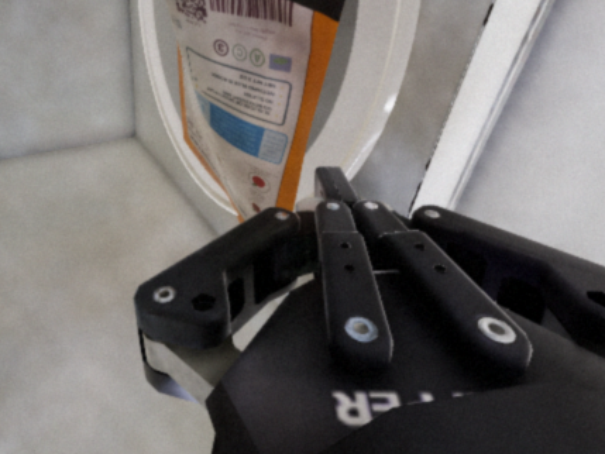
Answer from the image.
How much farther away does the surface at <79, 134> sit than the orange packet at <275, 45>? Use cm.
21.9 centimetres.
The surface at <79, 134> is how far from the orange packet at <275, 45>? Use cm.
32.2 centimetres.
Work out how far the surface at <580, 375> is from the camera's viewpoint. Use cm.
8.3 centimetres.
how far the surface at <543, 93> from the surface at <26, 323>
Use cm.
29.3 centimetres.
